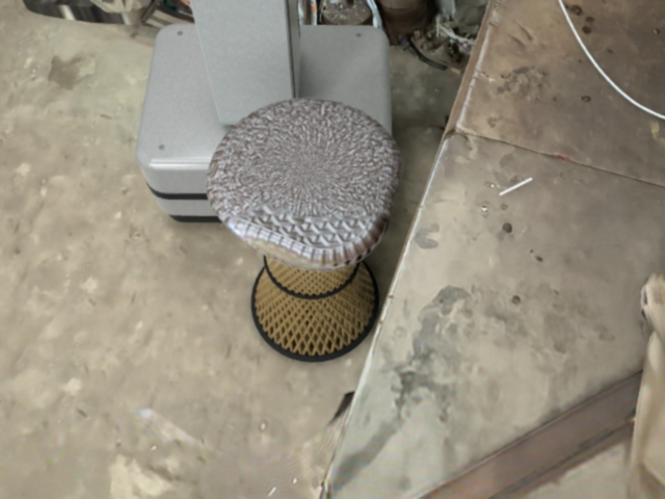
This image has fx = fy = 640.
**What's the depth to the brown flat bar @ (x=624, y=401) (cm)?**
51.1 cm

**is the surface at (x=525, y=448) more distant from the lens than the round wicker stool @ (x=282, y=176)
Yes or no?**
No

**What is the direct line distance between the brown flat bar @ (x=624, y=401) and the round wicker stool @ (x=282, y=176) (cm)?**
60.2 cm

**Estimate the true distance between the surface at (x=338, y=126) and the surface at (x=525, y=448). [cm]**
64.4 cm

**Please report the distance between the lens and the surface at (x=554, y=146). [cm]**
63.5 cm

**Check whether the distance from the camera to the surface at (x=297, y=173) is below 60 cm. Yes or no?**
No

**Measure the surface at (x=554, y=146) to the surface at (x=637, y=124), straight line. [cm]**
9.1 cm

